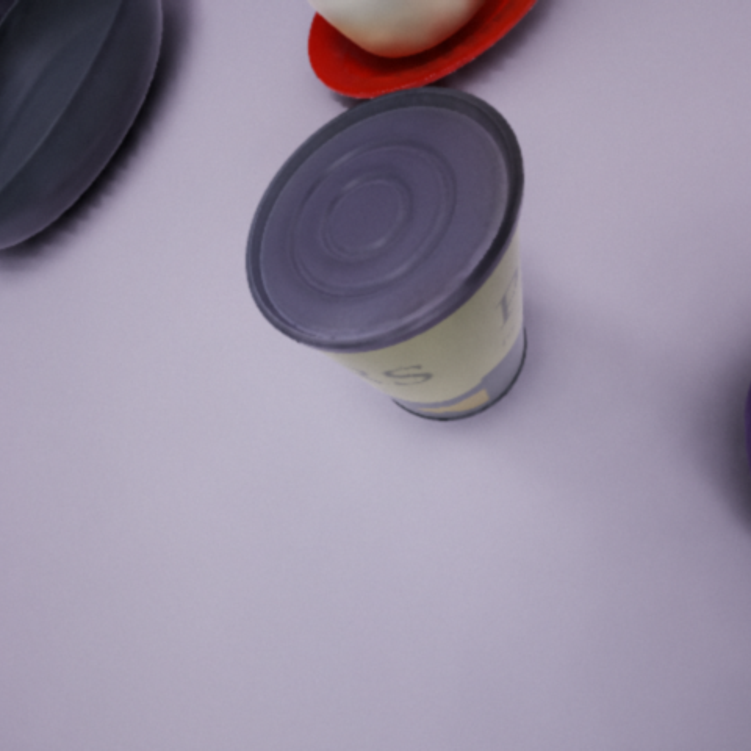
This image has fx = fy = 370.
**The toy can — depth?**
5.3 cm

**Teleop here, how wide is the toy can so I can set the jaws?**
4.3 cm

